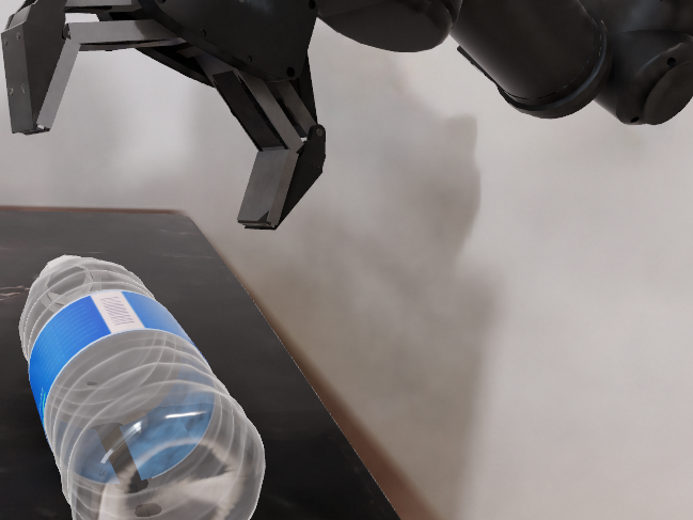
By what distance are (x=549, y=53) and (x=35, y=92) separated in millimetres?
331

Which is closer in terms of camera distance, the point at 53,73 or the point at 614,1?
the point at 53,73

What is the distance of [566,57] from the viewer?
0.545m

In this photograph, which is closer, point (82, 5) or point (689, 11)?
point (82, 5)

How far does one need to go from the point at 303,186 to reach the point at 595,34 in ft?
0.888

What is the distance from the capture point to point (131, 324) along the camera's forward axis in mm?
314

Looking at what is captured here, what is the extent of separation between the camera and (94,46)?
0.345 m

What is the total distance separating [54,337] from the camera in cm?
32.4

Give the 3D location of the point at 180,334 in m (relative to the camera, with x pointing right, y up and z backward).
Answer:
(-0.063, -0.028, -0.324)

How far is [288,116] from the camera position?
0.409 meters

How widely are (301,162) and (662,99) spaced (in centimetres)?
33.0

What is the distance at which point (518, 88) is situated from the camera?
568 mm

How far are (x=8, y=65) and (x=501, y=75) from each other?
325 mm

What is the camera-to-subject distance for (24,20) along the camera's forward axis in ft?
1.059

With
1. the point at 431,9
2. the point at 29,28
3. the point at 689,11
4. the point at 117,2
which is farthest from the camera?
the point at 689,11

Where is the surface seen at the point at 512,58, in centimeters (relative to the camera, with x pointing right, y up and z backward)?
(10.4, 12.7, -53.0)

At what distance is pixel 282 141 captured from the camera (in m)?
0.400
